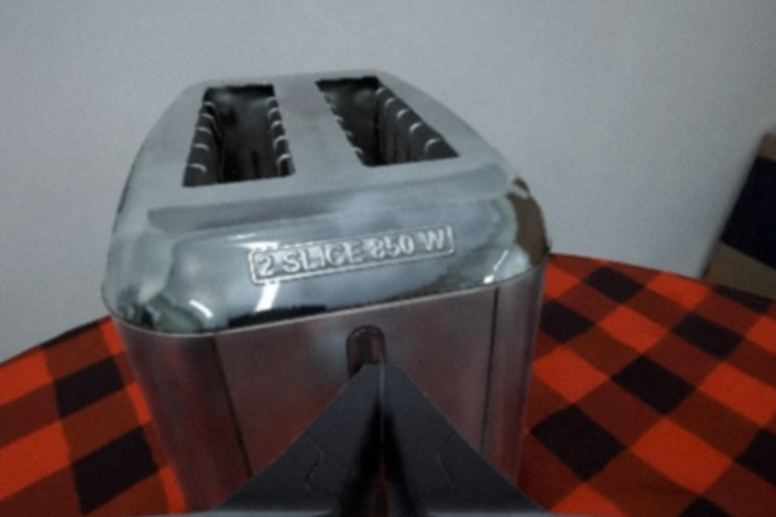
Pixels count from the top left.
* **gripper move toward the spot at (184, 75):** left 17 centimeters, up 9 centimeters, forward 34 centimeters
